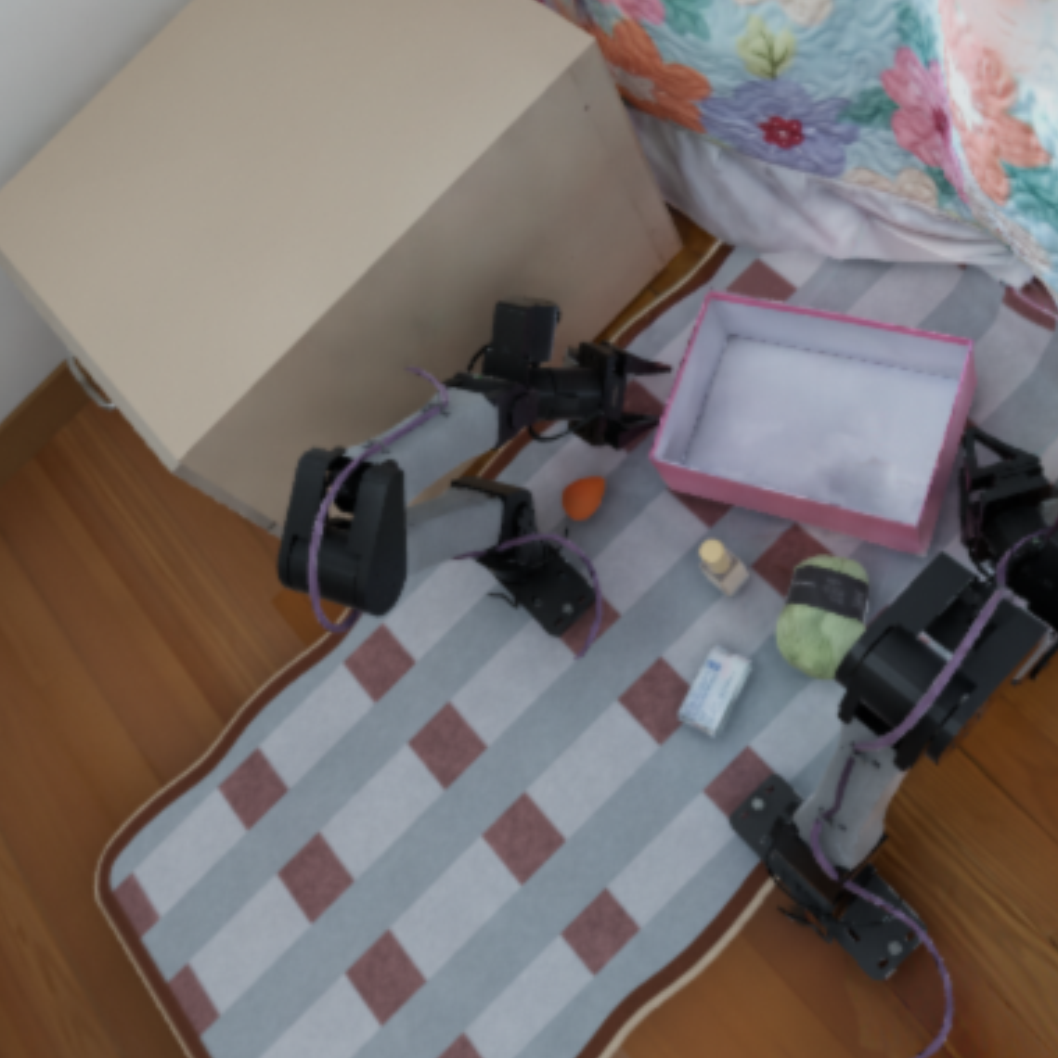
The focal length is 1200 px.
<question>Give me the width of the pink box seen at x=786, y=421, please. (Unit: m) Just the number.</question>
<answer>0.30</answer>
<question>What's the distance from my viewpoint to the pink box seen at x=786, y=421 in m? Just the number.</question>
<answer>1.34</answer>
